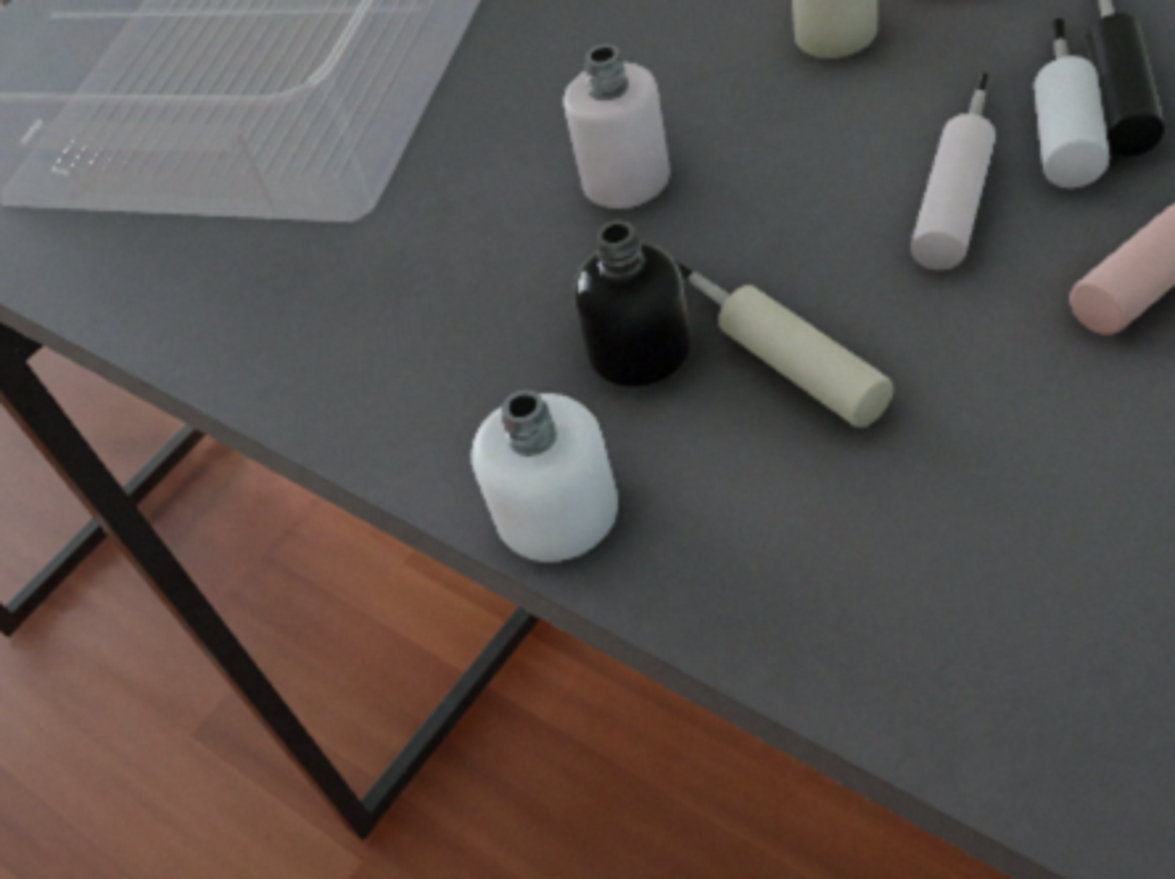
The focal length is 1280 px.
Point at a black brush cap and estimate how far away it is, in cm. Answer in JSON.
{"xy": [1107, 51], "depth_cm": 40.8}
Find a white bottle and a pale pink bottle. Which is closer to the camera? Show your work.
White bottle: pixel (547, 450), depth ~ 33.2 cm
Pale pink bottle: pixel (624, 164), depth ~ 41.8 cm
Depths: 33.2 < 41.8
Closer: white bottle
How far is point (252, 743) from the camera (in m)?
1.207
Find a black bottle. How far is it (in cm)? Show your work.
Location: (629, 323)
Edge pixels: (613, 222), (646, 385)
Span in the image = sqrt((646 - 613)**2 + (385 - 222)**2) = 166 px
Actual span ~ 5.0 cm
Distance from the camera = focal length * actual span / span in the image = 1280 * 5.0 / 166 = 38.6 cm
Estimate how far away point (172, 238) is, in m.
0.476
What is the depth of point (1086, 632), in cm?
30.8
